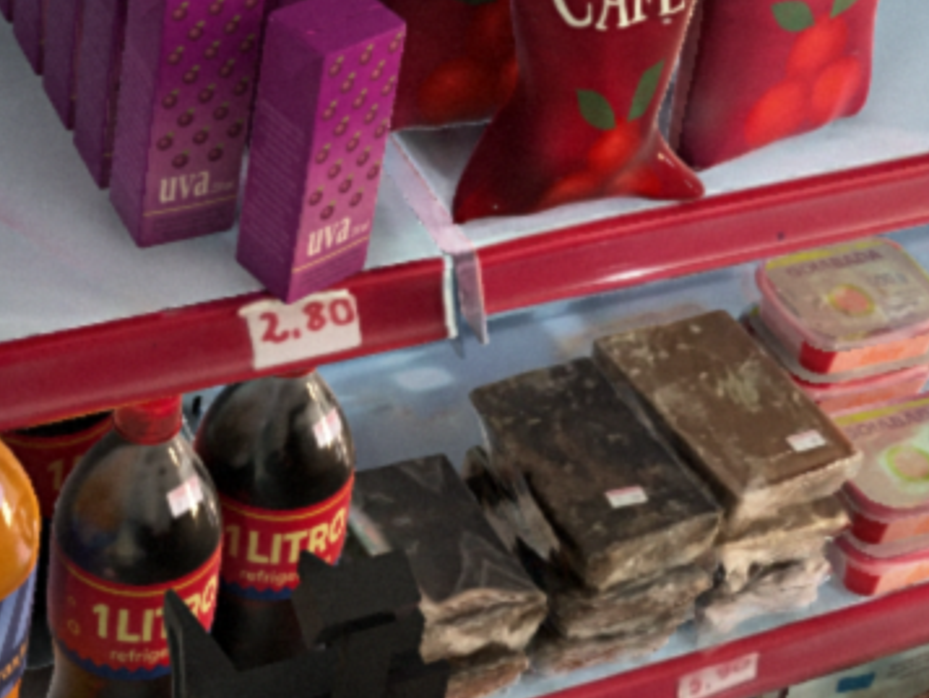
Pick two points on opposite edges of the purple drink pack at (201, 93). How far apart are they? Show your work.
Real size ~ 5.8 cm
Opposite edges: (120, 85), (249, 99)
Size in the image = sqrt((249 - 120)**2 + (99 - 85)**2) = 130 px
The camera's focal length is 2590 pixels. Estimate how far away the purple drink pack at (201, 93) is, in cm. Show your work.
Distance from the camera = focal length * real size / size in the image = 2590 * 5.8 / 130 = 115.6 cm
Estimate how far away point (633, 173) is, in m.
1.221
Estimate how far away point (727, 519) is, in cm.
142.5
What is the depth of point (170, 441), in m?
1.204
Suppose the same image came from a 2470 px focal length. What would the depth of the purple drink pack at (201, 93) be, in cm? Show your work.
Distance from the camera = focal length * real size / size in the image = 2470 * 5.8 / 130 = 110.2 cm
